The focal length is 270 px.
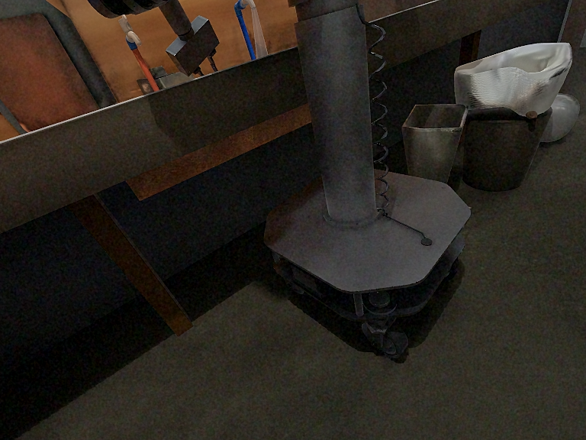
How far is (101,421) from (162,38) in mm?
1380

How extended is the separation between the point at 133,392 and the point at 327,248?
2.883 feet

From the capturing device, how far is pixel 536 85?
1.094 meters

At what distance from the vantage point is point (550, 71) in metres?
1.071

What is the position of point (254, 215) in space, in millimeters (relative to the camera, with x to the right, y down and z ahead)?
(-227, -29, 1609)

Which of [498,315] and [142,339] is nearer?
[498,315]

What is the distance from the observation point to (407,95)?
6.515ft

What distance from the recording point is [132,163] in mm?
630

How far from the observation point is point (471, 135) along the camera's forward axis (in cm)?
134.3

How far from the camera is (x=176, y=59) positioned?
769 mm

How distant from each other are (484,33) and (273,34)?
206.8cm

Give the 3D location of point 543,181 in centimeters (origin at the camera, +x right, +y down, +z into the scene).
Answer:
(127.6, -19.6, 138.9)

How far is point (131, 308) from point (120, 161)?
0.990m

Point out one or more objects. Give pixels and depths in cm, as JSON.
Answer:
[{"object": "blue pipe", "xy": [238, 11], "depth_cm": 108.2}, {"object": "grey open container", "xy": [427, 132], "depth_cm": 114.9}, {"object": "white plastic bag", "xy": [494, 88], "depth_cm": 113.7}]

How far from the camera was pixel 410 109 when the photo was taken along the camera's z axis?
2.067 m

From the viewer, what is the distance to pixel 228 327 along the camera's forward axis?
1.113 metres

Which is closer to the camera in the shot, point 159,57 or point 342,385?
point 342,385

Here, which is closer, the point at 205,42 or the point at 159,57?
the point at 205,42
